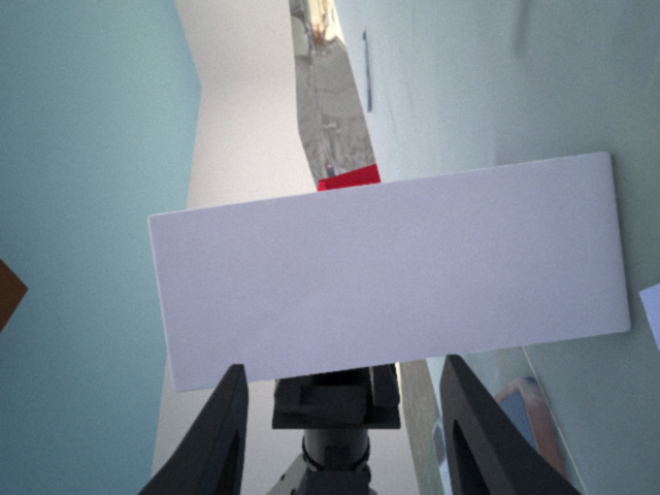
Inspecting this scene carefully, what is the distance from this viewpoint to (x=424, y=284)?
7.21 inches

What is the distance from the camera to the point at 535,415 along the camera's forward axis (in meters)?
0.275

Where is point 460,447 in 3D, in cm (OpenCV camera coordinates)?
(3.0, 4.6, 11.6)

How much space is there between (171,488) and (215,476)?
0.041ft

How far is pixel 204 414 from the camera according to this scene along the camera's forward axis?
10.5cm

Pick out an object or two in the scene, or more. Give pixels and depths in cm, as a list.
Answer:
- pen (367, 90): 88.7 cm

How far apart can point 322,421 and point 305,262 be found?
24.9 cm

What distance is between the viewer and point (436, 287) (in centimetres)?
18.3

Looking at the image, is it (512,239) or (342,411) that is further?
(342,411)

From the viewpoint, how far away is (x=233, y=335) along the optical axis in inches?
7.25

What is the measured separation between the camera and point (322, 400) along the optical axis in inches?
15.25

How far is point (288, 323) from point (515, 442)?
0.104 metres

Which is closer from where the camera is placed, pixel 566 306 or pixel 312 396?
pixel 566 306

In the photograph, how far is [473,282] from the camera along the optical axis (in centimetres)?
18.3

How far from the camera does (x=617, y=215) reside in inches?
7.20

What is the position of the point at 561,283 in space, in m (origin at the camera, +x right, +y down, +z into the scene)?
(0.085, 0.013, 0.183)

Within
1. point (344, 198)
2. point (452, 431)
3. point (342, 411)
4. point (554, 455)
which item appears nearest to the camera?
point (452, 431)

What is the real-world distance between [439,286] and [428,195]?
34mm
